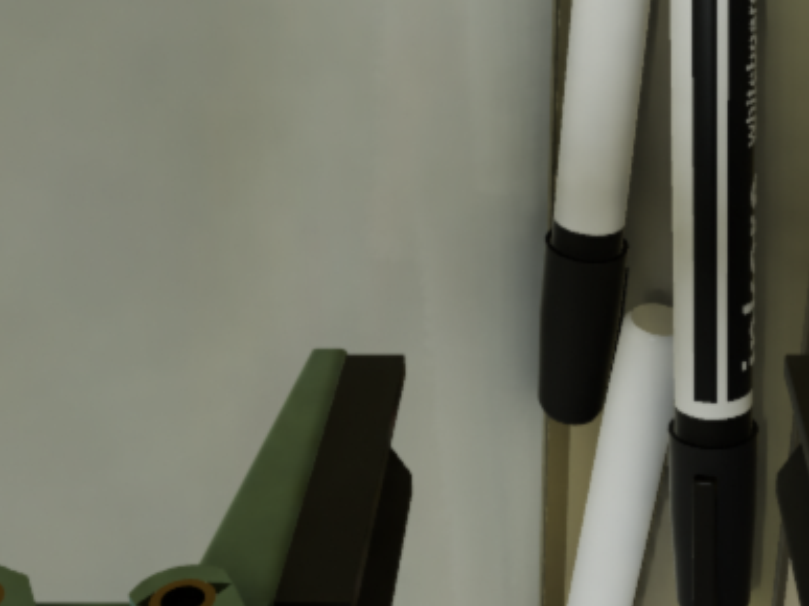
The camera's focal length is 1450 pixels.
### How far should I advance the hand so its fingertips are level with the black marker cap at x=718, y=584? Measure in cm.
Around 3.6 cm.

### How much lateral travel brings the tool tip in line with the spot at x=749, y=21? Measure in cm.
Right 2.4 cm.

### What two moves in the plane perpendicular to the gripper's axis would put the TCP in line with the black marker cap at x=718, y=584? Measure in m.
Right 0.022 m, down 0.057 m.

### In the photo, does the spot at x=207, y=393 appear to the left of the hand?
Yes.

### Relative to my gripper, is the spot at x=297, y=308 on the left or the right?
Left.

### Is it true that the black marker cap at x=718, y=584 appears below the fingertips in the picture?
Yes.

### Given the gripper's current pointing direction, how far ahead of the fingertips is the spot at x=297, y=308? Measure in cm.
Around 3.7 cm.

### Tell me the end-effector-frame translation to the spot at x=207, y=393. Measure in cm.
Left 5.9 cm, down 1.2 cm, forward 2.5 cm.

